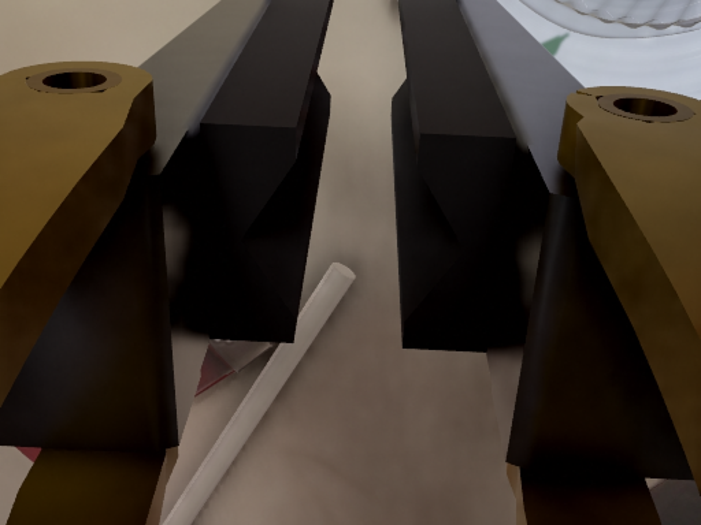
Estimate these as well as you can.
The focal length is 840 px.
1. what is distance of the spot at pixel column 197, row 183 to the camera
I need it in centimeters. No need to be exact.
~7 centimeters.
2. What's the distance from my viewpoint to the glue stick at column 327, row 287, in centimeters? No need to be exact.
~21 centimeters.
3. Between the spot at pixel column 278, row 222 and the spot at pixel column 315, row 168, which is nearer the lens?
The spot at pixel column 278, row 222.
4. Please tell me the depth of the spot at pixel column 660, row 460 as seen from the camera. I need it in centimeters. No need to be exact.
~6 centimeters.
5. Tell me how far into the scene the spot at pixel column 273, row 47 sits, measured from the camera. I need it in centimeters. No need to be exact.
~9 centimeters.
